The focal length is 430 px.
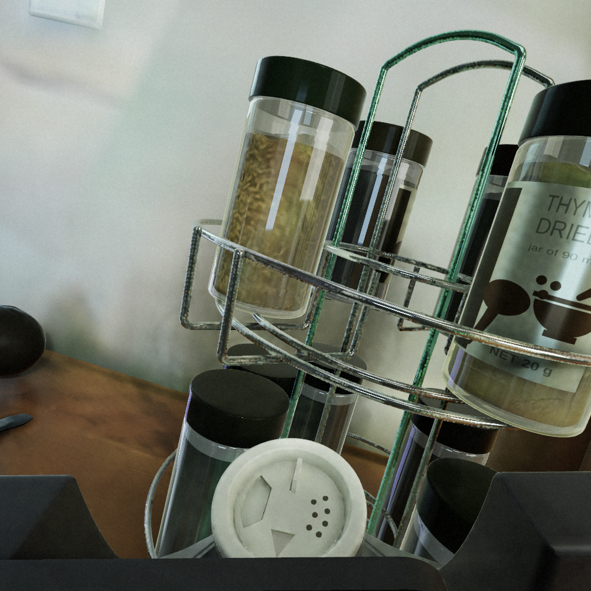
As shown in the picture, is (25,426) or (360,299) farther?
(25,426)

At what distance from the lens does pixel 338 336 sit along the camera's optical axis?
0.36 metres

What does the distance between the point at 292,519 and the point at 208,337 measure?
11.07 inches

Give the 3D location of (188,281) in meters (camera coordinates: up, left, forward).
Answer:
(0.005, 0.035, 0.141)

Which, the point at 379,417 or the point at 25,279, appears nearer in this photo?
the point at 379,417

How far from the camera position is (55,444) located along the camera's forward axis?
286mm

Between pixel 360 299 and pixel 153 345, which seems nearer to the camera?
pixel 360 299

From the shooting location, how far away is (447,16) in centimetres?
30.3

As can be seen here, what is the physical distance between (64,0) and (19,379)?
0.31 meters

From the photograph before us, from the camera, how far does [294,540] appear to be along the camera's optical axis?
0.11 metres

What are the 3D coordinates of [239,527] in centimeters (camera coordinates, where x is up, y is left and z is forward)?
(-5.9, 1.4, 10.9)

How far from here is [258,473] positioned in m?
0.12

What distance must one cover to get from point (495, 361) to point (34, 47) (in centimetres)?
42.4

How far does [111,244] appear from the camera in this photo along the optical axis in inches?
14.92

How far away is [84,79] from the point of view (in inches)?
13.96

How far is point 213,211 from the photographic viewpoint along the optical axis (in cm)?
35.8

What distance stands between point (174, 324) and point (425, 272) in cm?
22.0

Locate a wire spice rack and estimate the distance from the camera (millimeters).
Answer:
(485, 338), 100 millimeters
